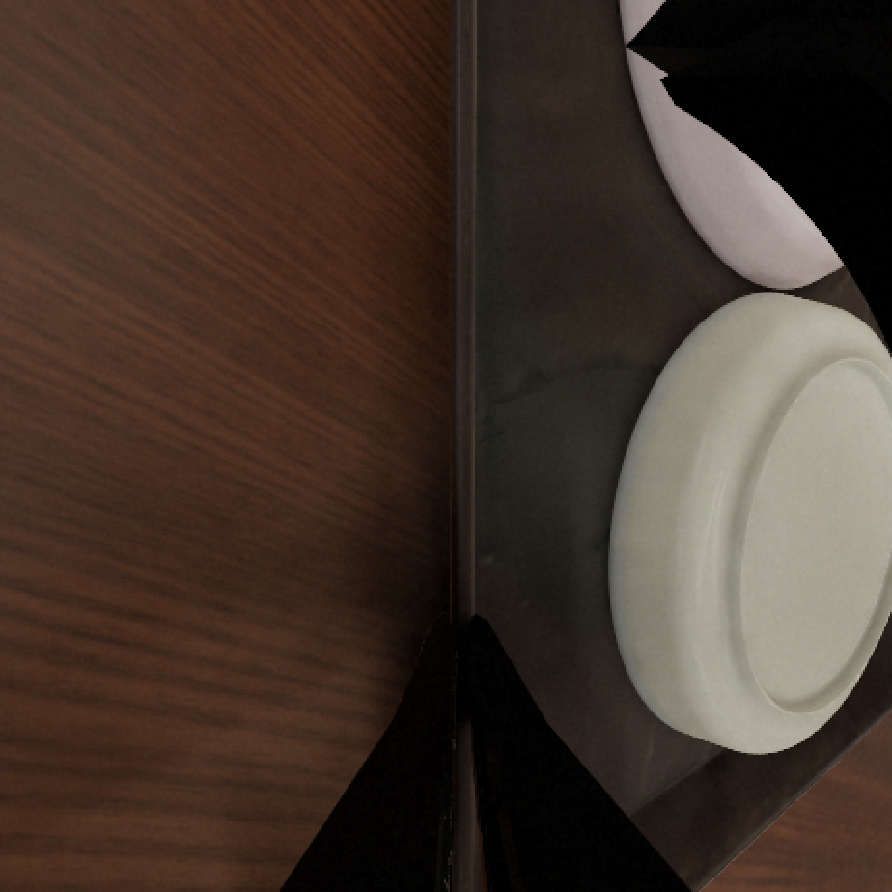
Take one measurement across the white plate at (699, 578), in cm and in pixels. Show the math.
Physical span ≈ 15.1 cm
Opposite edges: (706, 741), (816, 302)
Span in the image = √((816 - 706)² + (741 - 302)²) = 453 px
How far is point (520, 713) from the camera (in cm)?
6.0
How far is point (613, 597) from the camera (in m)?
0.127
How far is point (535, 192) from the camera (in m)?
0.107
